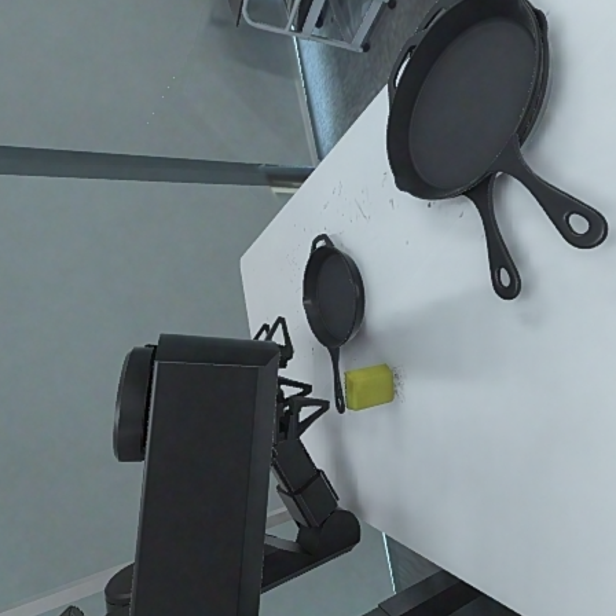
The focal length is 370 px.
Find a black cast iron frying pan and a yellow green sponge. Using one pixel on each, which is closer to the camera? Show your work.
Black cast iron frying pan: at (337, 307), depth ≈ 82.4 cm
Yellow green sponge: at (363, 392), depth ≈ 64.7 cm
Compare the depths: 64.7 < 82.4
Closer: yellow green sponge
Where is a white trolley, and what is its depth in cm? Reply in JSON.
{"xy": [356, 28], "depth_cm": 183.6}
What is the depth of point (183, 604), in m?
0.230
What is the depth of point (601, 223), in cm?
31.6
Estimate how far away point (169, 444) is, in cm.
23.1
